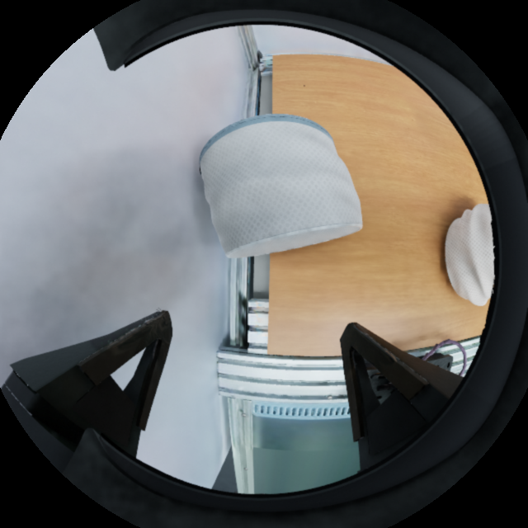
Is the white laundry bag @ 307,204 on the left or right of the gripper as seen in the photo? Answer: right
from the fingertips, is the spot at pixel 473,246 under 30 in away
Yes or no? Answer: yes
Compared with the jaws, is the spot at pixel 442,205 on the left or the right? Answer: right
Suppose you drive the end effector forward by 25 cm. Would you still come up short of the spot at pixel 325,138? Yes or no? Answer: no
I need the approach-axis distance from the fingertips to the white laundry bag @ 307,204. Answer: 7.7 cm
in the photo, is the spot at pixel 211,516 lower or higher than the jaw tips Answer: lower
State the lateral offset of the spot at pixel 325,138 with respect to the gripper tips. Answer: right 6.2 cm
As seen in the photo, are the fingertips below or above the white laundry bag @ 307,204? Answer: below
